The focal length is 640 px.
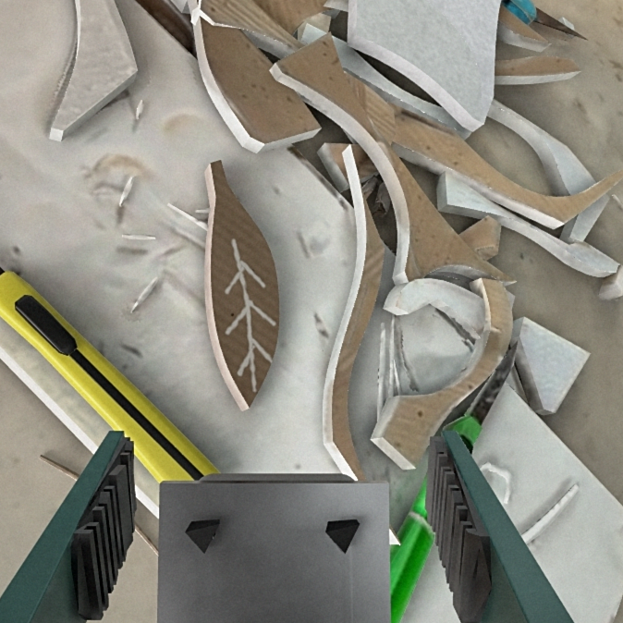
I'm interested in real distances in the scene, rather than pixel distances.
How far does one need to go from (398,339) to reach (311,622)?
0.836ft

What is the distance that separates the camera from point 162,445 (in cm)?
24.8

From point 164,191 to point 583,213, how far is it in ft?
0.912

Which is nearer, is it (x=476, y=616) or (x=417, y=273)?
(x=476, y=616)

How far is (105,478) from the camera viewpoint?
15.2 cm

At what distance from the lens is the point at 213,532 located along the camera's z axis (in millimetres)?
73

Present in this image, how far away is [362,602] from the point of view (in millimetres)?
75

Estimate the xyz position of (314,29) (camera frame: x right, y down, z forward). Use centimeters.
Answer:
(0.2, -16.1, 36.7)

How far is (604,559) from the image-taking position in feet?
1.118

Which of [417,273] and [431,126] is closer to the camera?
[417,273]

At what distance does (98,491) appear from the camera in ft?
0.478

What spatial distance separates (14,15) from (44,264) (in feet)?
0.391

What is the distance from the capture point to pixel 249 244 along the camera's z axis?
0.958ft

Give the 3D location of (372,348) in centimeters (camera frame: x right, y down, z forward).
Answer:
(3.0, 1.8, 31.6)

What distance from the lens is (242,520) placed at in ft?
0.246

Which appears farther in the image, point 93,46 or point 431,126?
point 431,126

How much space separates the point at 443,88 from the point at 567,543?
257mm

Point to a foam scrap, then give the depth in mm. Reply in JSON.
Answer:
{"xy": [440, 155], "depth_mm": 379}
